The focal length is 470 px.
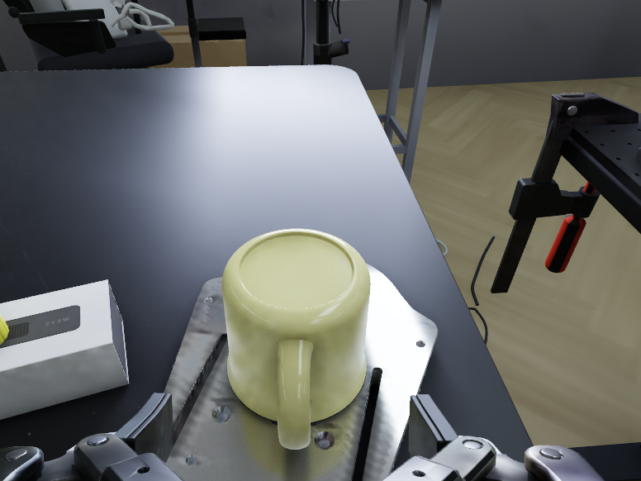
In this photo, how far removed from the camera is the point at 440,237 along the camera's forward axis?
168.9 centimetres

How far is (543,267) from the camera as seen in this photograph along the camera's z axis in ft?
5.175

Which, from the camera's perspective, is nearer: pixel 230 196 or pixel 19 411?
pixel 19 411

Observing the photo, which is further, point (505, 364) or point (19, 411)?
point (505, 364)

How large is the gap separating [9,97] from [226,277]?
67.0cm

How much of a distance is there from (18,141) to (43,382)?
43.8cm

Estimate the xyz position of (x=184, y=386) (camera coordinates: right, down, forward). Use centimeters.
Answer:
(-9.0, 9.6, 30.5)

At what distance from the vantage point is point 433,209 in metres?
1.827

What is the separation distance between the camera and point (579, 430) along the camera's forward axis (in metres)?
1.115

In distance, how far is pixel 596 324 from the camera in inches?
54.48

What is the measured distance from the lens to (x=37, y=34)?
1.518 metres

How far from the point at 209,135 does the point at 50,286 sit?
0.305 meters

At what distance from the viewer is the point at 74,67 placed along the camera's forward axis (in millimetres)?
1610

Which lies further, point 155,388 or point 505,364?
point 505,364

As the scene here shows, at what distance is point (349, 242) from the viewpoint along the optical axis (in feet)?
1.519

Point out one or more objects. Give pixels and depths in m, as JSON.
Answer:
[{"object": "yellow cup", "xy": [278, 292], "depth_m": 0.256}]

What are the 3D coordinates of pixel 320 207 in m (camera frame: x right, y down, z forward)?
(-0.001, -0.035, 0.510)

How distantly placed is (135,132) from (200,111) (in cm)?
10.3
